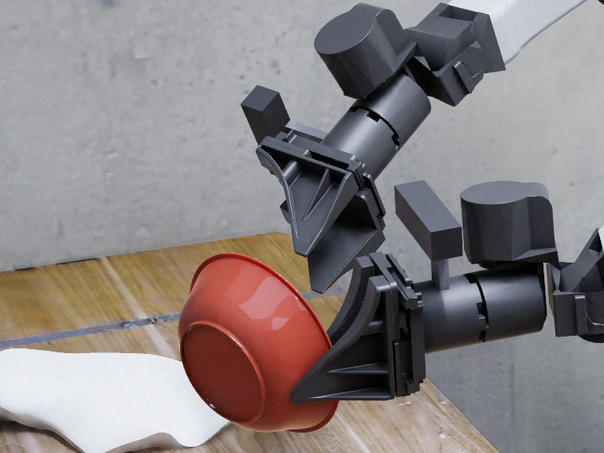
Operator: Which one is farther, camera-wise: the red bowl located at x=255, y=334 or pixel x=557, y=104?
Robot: Pixel x=557, y=104
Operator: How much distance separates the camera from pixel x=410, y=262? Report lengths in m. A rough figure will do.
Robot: 2.9 m
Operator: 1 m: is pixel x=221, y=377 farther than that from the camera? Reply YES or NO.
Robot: YES
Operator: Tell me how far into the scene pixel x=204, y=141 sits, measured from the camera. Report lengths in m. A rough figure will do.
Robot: 2.8 m
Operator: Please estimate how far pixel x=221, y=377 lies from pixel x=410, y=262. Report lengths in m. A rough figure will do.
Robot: 1.0 m
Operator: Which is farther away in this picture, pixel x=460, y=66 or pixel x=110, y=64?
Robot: Pixel x=110, y=64
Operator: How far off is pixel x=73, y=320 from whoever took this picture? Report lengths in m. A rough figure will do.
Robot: 2.6 m
